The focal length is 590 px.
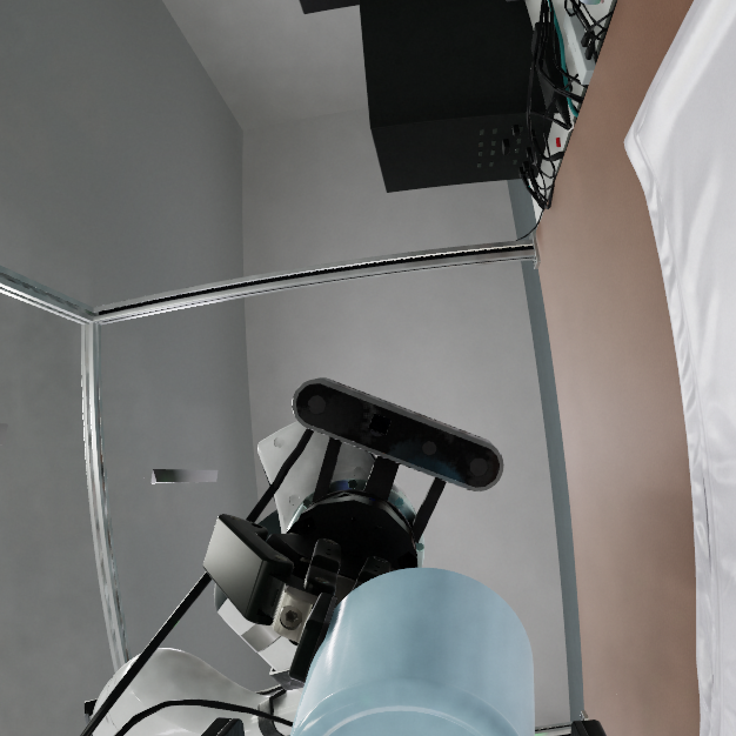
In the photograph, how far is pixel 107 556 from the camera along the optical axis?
4.379 feet

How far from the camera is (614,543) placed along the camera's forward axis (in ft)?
2.848

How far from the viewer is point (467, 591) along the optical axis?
0.568 feet

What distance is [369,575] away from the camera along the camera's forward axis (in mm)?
230

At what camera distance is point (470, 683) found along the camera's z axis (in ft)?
0.379

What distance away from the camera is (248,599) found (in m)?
0.210

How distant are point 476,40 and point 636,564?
0.985 metres

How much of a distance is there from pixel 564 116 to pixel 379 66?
390 mm

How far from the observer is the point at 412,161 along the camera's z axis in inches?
45.11

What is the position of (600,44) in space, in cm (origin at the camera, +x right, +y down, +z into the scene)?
(29.7, -44.1, 66.7)

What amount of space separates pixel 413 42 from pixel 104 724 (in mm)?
1202

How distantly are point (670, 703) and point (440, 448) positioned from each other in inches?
22.87

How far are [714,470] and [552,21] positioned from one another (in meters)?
0.731

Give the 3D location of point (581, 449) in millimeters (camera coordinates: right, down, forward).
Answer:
(409, 154, 1072)

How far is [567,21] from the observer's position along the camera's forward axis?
73.4 cm

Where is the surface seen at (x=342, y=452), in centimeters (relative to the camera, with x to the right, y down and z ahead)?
(-1.6, 5.1, 36.0)

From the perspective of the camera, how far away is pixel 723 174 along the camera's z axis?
39.9 centimetres
